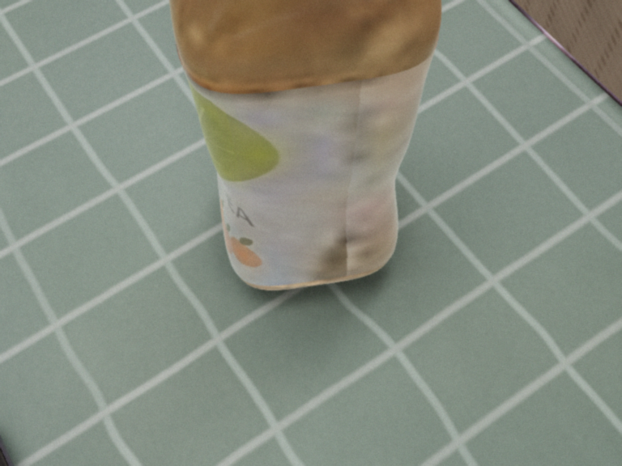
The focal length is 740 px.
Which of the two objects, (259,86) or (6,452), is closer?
(259,86)

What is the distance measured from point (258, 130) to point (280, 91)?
1.6cm

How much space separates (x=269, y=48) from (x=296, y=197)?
0.214ft

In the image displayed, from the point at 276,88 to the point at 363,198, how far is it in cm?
6.6

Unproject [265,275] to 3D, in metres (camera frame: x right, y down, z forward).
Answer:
(-0.015, 0.014, 0.251)

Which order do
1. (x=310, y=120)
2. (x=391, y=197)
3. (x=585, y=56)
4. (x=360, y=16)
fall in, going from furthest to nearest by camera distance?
(x=585, y=56), (x=391, y=197), (x=310, y=120), (x=360, y=16)

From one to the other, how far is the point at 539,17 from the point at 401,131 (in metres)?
0.907

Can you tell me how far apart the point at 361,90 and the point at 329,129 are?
0.016 m

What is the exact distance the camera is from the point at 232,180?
201 millimetres

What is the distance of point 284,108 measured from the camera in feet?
0.556

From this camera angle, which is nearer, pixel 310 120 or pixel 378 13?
pixel 378 13

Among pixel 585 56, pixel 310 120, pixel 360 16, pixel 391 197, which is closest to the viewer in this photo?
pixel 360 16

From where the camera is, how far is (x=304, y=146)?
0.609 feet

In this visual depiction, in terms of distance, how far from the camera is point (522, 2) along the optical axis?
1.056 m

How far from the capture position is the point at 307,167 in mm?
195

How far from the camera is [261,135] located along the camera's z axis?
17.9 cm

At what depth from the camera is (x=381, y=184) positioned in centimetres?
21.5

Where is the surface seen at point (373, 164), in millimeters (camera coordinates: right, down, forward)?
(17, -18, 200)

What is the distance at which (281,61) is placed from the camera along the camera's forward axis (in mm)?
155

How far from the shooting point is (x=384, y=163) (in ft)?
0.661

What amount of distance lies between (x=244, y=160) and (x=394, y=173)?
49mm

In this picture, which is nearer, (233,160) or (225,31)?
(225,31)

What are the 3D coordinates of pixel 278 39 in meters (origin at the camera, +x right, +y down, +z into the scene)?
(-0.007, -0.039, 0.151)
